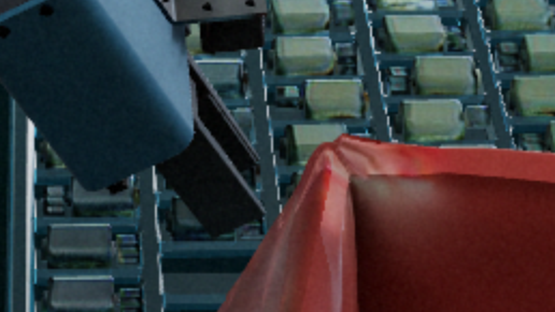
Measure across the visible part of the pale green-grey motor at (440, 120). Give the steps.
Real span ≈ 4.0 cm
Edges: (393, 122), (489, 118)
Span in pixels = sqrt((489 - 393)^2 + (122 - 118)^2) = 96 px
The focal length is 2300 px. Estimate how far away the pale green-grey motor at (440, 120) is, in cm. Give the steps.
Depth = focal length * real span / span in pixels = 2300 * 4.0 / 96 = 95.8 cm
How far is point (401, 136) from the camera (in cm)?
97.4
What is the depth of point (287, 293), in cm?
60.5
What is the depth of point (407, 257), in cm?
64.3
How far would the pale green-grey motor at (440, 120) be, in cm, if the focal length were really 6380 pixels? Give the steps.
Depth = focal length * real span / span in pixels = 6380 * 4.0 / 96 = 265.8 cm
